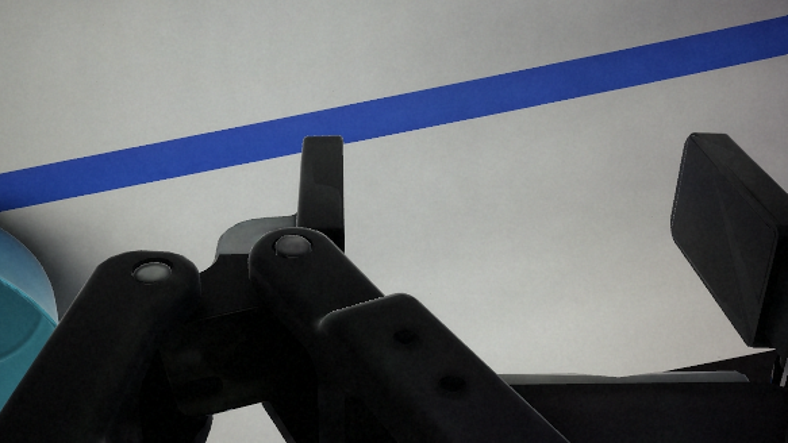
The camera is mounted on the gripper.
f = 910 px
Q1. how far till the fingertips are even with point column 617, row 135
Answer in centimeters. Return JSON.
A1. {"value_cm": 31.2}

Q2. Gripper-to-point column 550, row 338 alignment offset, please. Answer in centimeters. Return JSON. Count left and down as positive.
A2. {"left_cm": -10.4, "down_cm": 28.6}

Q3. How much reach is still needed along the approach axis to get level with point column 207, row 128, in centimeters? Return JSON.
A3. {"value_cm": 28.8}

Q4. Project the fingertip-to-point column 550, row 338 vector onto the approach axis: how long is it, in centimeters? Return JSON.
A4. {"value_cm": 33.2}

